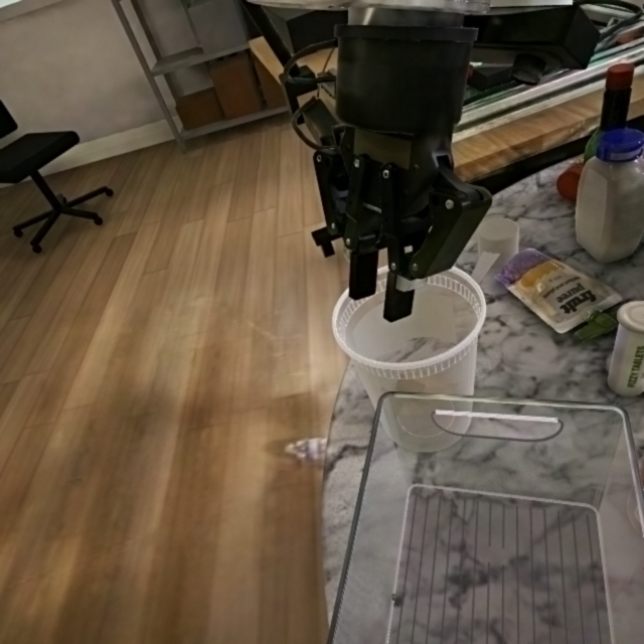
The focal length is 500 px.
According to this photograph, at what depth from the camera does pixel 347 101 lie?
27.2cm

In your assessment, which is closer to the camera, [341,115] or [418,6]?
[418,6]

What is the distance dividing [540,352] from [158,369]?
151.5 centimetres

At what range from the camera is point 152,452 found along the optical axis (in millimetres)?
1503

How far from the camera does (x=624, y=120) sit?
20.60 inches

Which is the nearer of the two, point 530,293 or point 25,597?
point 530,293

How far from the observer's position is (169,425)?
61.61 inches

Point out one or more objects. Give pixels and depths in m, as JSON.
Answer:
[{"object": "white bottle", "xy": [621, 211], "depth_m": 0.501}, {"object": "fruit puree pouch", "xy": [576, 292], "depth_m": 0.509}]

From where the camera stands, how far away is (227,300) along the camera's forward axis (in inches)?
77.38

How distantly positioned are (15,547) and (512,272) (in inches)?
59.57

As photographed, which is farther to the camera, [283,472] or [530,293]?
[283,472]

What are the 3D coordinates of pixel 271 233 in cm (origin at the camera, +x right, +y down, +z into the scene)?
(-23.1, -40.0, 224.8)

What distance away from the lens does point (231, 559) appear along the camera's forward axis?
1199 mm

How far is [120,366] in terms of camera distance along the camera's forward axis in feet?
6.023

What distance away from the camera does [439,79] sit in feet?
0.834

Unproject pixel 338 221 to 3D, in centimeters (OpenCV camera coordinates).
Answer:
(1.2, -7.1, 35.3)

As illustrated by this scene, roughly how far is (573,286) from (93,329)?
1.962m
